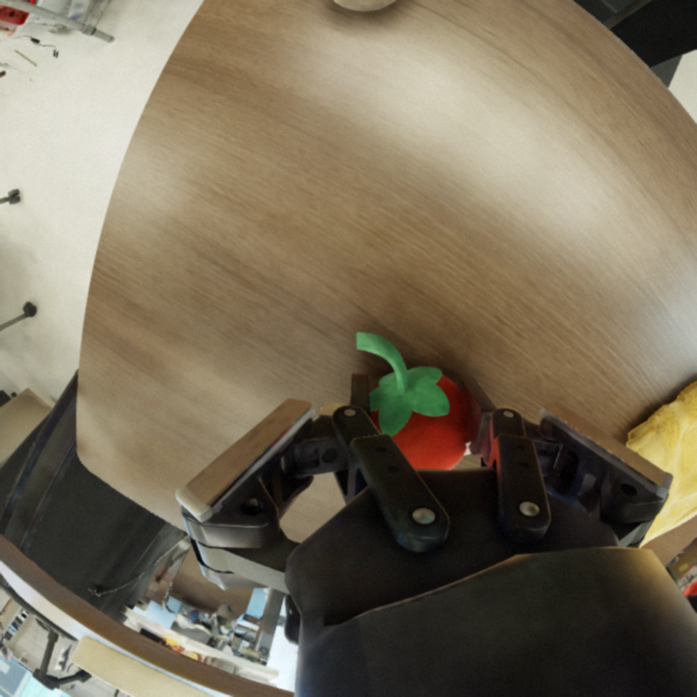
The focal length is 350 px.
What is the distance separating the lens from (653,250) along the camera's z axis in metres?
0.134

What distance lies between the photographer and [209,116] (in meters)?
0.133

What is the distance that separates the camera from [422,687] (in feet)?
0.079

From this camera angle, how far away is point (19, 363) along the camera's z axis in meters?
1.146

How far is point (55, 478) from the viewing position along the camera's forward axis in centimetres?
21.0

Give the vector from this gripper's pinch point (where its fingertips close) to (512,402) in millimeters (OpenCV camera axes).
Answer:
(59, 8, 7)

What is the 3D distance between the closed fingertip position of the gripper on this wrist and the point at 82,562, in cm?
104.9

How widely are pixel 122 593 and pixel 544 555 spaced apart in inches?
45.28

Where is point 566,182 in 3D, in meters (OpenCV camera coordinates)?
(0.102, -0.077, 0.130)

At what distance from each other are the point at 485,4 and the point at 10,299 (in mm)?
1781

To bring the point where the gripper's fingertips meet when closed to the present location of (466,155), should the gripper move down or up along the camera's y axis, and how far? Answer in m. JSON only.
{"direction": "up", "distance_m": 0.105}

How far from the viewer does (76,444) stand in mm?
231

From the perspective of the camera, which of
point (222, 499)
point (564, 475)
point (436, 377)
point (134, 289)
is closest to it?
point (222, 499)

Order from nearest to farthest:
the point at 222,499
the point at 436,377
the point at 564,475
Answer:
the point at 222,499, the point at 564,475, the point at 436,377

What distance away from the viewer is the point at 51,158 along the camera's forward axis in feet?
2.565

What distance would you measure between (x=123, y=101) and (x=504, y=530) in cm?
122.3

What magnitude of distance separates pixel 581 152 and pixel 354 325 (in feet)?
0.464

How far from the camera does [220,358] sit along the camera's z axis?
7.16 inches

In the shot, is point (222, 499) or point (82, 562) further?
point (82, 562)

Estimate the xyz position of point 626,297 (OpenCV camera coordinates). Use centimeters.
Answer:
(14.8, -2.7, 14.6)

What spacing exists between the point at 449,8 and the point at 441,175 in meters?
0.087

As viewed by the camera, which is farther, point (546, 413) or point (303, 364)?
point (303, 364)

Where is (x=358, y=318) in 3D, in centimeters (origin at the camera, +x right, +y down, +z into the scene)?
(0.5, -1.4, 16.6)

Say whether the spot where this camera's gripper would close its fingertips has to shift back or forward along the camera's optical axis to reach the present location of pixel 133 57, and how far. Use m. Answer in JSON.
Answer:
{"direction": "forward", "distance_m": 0.482}

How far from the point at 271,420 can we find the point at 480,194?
4.96 inches

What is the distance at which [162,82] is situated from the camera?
12.5cm

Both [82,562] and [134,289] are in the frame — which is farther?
[82,562]
